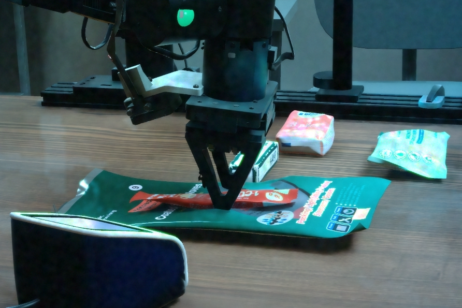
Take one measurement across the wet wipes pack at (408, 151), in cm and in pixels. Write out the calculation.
Physical span ≈ 7.2 cm
Edges: (375, 148), (445, 155)
Span in pixels = √((445 − 375)² + (155 − 148)²) = 70 px
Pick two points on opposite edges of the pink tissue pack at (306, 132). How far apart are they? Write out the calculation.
Physical span ≈ 6.3 cm
Edges: (279, 130), (334, 135)
Span in pixels = √((334 − 279)² + (135 − 130)²) = 55 px
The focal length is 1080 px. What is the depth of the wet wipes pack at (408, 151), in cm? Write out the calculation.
Depth = focal length × physical span ÷ span in pixels = 1080 × 7.2 ÷ 70 = 111.1 cm
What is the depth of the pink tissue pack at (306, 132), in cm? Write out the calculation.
Depth = focal length × physical span ÷ span in pixels = 1080 × 6.3 ÷ 55 = 123.7 cm
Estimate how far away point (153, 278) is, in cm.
79.1
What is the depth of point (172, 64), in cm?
139.3
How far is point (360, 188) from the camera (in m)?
0.984
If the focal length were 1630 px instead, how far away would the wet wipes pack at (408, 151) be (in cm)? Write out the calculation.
Depth = focal length × physical span ÷ span in pixels = 1630 × 7.2 ÷ 70 = 167.7 cm
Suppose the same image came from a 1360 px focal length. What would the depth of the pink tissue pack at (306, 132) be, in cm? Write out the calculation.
Depth = focal length × physical span ÷ span in pixels = 1360 × 6.3 ÷ 55 = 155.8 cm
